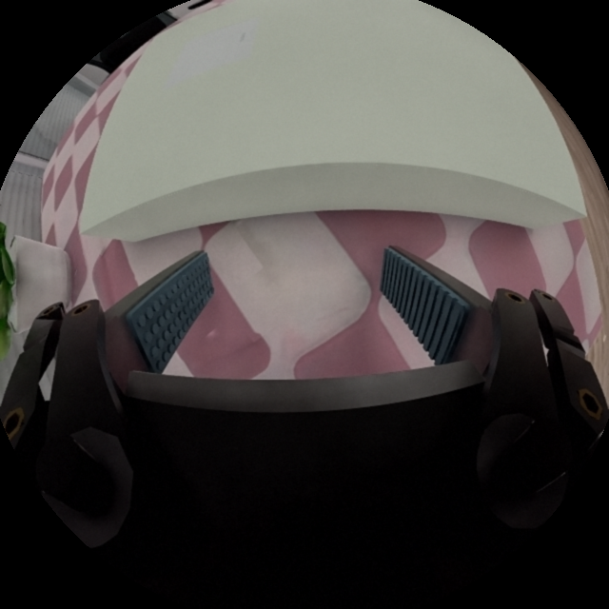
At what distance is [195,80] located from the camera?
2.72 inches

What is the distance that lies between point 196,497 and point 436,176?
0.108 metres

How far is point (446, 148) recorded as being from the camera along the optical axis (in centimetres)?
6.0

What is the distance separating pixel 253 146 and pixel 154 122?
0.246 ft

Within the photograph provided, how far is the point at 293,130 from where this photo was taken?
6.8 centimetres

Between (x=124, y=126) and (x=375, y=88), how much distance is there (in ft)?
0.495

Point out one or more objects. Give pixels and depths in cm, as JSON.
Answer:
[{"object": "pale green flat box", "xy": [419, 128], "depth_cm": 6.1}]

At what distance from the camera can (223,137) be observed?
0.234 ft

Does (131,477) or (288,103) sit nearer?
(131,477)

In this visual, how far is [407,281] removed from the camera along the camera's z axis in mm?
78

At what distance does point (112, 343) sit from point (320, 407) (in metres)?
0.049

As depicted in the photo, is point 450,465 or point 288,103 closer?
point 450,465

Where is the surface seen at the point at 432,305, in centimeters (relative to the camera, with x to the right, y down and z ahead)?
(4.0, 0.0, 6.2)

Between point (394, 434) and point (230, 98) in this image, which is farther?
point (230, 98)

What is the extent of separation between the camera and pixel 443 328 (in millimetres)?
56

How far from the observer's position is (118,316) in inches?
1.65

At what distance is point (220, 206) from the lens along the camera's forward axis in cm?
10.5

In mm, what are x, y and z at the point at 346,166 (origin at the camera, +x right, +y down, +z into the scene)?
(15, -50, 69)
